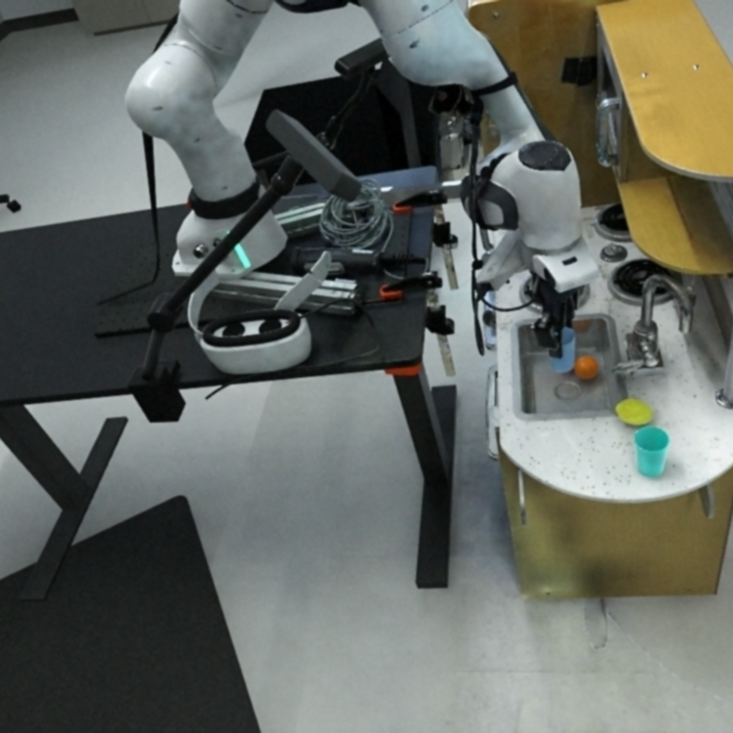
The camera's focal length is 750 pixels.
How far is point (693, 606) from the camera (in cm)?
154.8
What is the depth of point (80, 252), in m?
1.69
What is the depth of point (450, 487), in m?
1.84
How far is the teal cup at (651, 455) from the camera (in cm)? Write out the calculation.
Actual span ≈ 7.5 cm
Endpoints: (651, 426), (651, 476)
Span in the image = 476 - 426 = 50 px
Depth = focal length · actual span / span in the image = 750 · 7.5 / 50 = 112.5 cm
